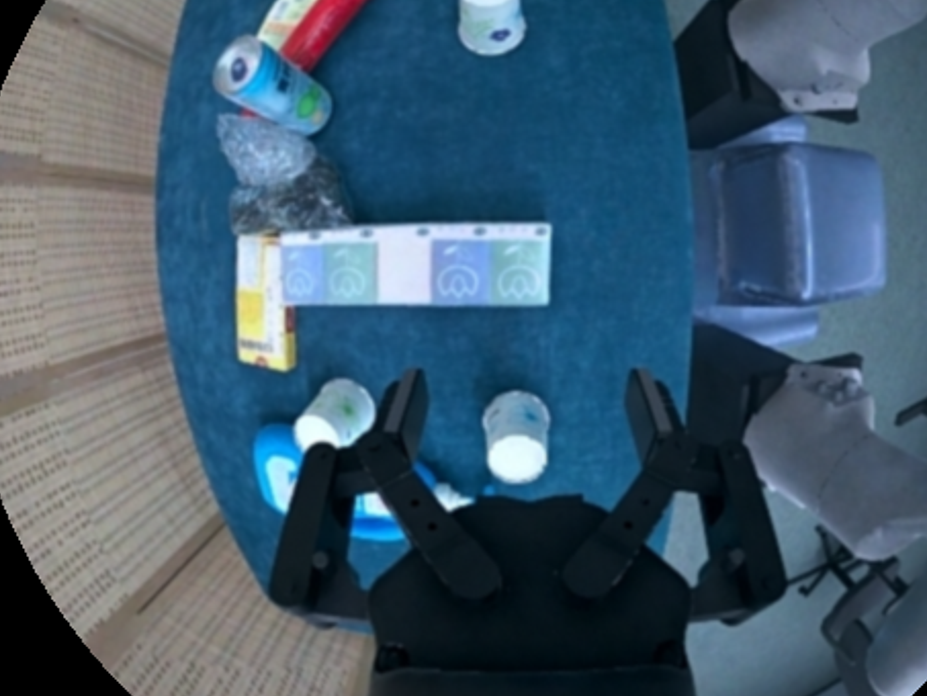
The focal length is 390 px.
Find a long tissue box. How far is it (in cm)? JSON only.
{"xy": [418, 256], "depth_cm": 33.7}
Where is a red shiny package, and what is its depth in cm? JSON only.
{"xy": [303, 39], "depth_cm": 30.7}
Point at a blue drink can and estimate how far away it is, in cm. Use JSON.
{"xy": [248, 72], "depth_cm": 22.0}
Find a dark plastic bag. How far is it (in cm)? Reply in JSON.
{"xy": [267, 203], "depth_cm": 32.2}
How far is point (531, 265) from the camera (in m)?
0.342
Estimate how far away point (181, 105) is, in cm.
34.4
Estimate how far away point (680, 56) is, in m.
0.477
